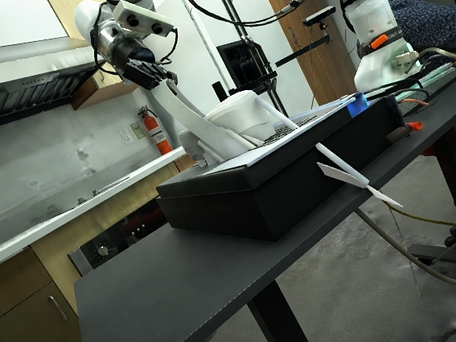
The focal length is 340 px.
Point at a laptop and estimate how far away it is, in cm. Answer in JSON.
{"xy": [224, 178], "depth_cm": 50.5}
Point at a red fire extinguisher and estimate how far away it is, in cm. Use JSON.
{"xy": [161, 145], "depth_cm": 241.1}
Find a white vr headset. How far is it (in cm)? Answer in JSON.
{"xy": [240, 133], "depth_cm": 59.4}
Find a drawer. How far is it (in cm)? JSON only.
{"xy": [10, 290], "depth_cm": 118.3}
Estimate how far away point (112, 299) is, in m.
0.607
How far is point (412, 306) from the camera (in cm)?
128.6
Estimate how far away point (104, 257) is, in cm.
141.2
